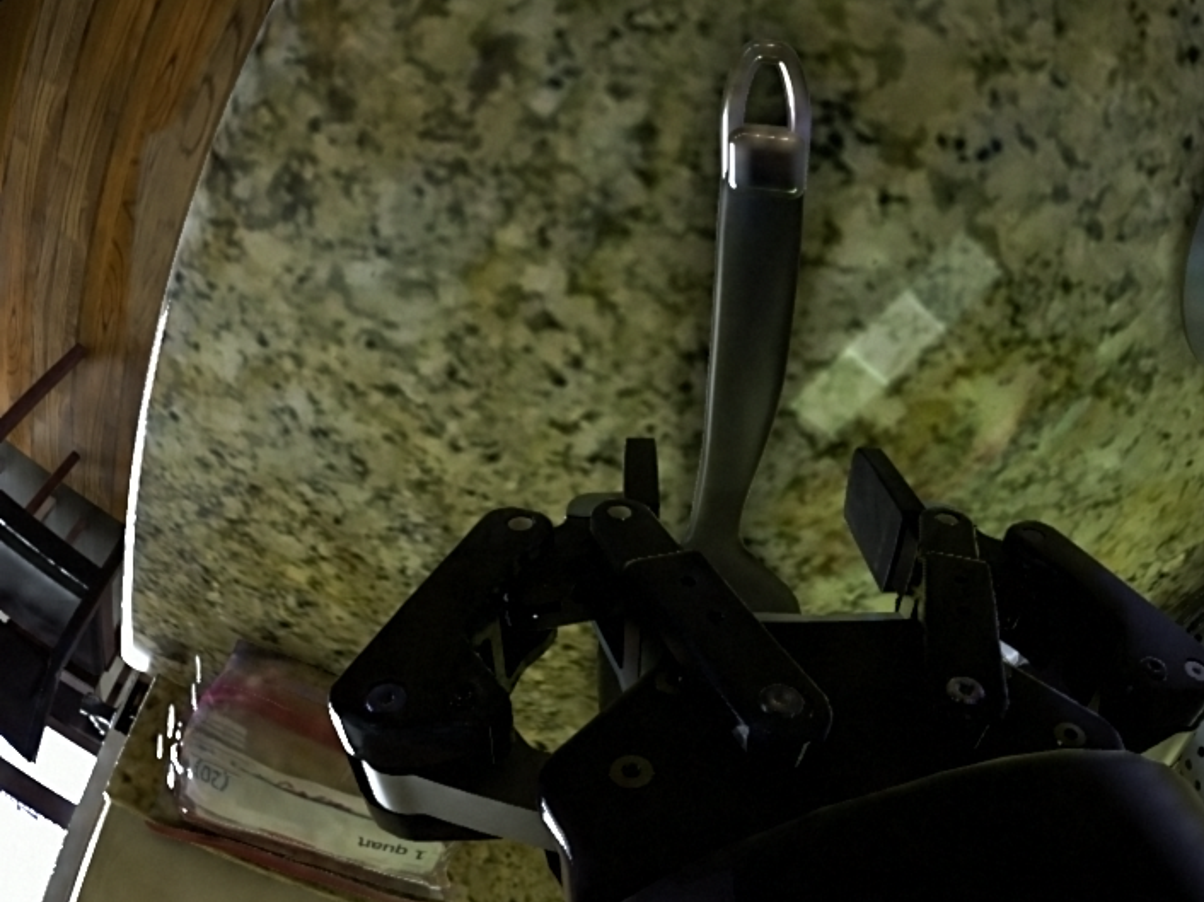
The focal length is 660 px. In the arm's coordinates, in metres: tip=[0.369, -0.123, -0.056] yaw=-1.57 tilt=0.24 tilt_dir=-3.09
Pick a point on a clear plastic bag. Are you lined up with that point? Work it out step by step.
Clear plastic bag: at (239, 756)
Going straight down, the gripper lands at: (739, 409)
Offset right in the picture ≈ -0.237 m
Offset up in the picture ≈ -0.209 m
Picture right, in the arm's axes = (cos(yaw), sin(yaw)) = (cos(-1.57), sin(-1.57)) = (0.001, -1.000)
Picture up, in the arm's axes = (-sin(yaw), cos(yaw)) = (1.000, 0.001)
Move = offset right × picture right + offset up × picture up = -0.237 × (0.001, -1.000) + (-0.209) × (1.000, 0.001) = (-0.209, 0.237) m
Target = tip + move = (0.369, -0.123) + (-0.209, 0.237) = (0.160, 0.114) m
Length of the move = √((-0.209)² + 0.237²) = 0.316 m
Lined up (within 0.02 m)? 0.316 ≥ 0.02, so no
